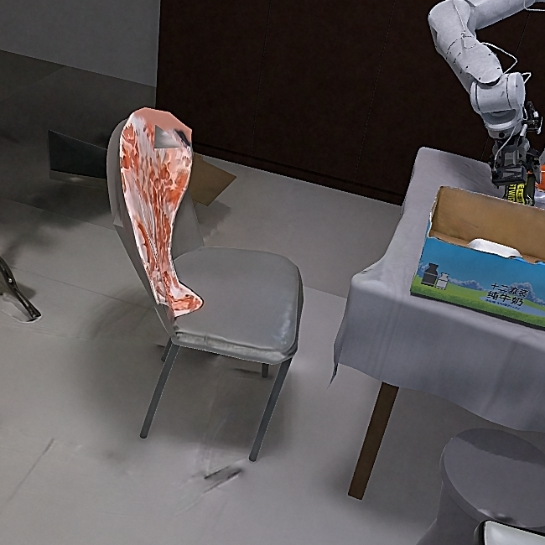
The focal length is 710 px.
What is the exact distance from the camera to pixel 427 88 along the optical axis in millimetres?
2976

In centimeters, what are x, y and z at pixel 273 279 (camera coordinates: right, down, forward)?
(0.2, 1.9, 192.2)

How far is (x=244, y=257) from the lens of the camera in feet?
6.493

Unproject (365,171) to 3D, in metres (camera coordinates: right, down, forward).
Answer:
(0.421, -0.458, 3.249)

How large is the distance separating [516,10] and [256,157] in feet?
5.735

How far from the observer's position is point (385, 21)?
2.883 m

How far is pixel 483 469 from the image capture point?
4.988ft

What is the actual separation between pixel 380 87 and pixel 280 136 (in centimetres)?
51.0

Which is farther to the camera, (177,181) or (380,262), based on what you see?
(177,181)

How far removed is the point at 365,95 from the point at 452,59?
1408mm

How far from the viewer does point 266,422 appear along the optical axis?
1888 millimetres

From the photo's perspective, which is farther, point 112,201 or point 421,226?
point 421,226

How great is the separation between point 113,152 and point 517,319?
920 millimetres

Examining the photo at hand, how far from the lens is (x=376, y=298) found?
145.7 centimetres

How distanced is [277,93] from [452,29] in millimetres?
1520

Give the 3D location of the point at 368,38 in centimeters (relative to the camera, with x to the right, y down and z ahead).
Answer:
(39.2, -95.9, 293.8)

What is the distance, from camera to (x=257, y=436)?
6.303ft

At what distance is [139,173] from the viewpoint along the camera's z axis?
5.269 ft

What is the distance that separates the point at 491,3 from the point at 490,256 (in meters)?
0.762

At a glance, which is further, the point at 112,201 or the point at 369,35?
the point at 369,35

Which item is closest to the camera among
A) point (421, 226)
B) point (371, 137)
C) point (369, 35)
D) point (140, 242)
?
point (140, 242)

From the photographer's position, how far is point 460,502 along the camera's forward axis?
146.3cm

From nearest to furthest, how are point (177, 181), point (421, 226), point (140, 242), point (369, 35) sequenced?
1. point (140, 242)
2. point (421, 226)
3. point (177, 181)
4. point (369, 35)
